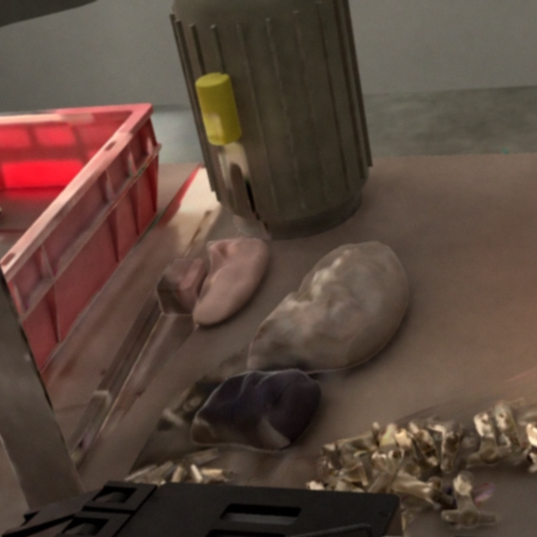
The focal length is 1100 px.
(1) I'm about to grab the black rag at <274, 426>. How wide is it in inches? Just the number.
Solution: 3.4
(2) How far does the camera sit from the metal fitting at <507, 406> in inches? Just the number.
Solution: 31.6
(3) Checking: how far is the black rag at <274, 426> from my camera right now in inches? Just the number.
Solution: 32.2
